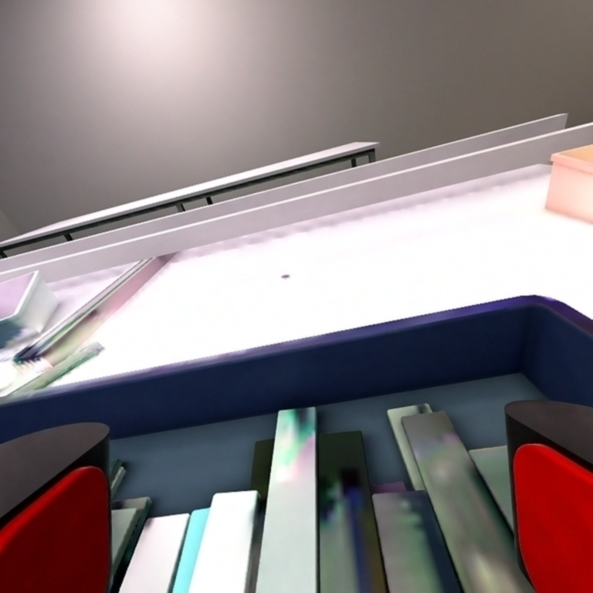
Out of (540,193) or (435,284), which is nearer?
(435,284)

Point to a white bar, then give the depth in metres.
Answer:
[233, 563], 0.112 metres

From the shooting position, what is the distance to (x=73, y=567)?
0.051 meters

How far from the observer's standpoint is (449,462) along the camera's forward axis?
124 millimetres

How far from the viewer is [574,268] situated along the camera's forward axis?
0.242 m

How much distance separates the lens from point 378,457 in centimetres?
14.3

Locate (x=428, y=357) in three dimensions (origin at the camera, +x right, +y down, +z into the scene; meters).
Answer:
(0.080, 0.037, 0.160)

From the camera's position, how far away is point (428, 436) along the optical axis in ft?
0.447

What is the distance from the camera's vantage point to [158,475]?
0.538 ft

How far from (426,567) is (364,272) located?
0.871 ft

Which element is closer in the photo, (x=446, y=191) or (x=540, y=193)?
(x=540, y=193)

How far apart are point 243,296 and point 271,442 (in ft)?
0.708

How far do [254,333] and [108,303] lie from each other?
0.889ft

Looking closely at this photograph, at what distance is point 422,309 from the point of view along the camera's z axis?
243 mm

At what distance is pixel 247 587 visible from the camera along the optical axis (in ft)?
0.350

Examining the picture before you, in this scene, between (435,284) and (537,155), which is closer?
(435,284)

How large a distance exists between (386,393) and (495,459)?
0.062 m

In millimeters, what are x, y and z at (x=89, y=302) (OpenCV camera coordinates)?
(-317, 9, 407)
